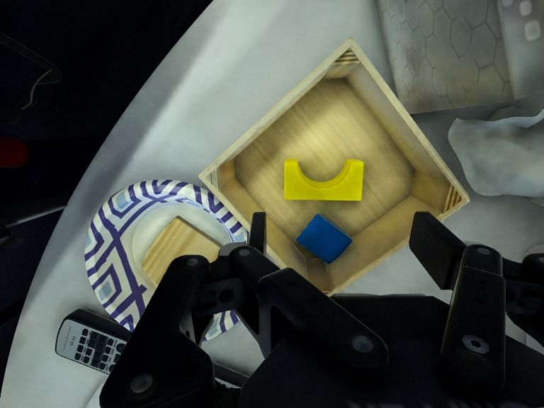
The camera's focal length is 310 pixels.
What distance separates the yellow block at (293, 176) from the camera?

~9.3 in

Guess how far point (224, 399) is from the lens.

~2.8 in

Distance between the blue block at (316, 236) and point (390, 78) please

~5.5 in

Point (263, 235) or the blue block at (316, 236): which one is nearer the camera?

Point (263, 235)

